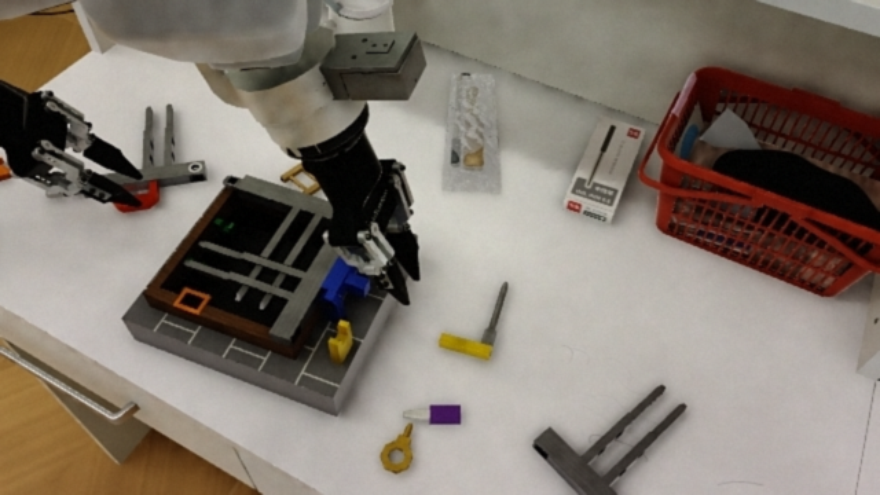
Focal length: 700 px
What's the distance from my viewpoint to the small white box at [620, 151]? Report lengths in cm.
Seen from the camera, the small white box at [620, 151] lies at a depth of 81.3 cm.

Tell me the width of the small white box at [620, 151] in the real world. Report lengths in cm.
Width-wise, the small white box at [620, 151] comes in at 5.5 cm.

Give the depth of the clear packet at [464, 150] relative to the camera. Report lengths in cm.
The camera sees the clear packet at [464, 150] at a depth of 81.9 cm.

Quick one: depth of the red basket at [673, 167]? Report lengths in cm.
Judging by eye, the red basket at [673, 167] is 67.8 cm from the camera.

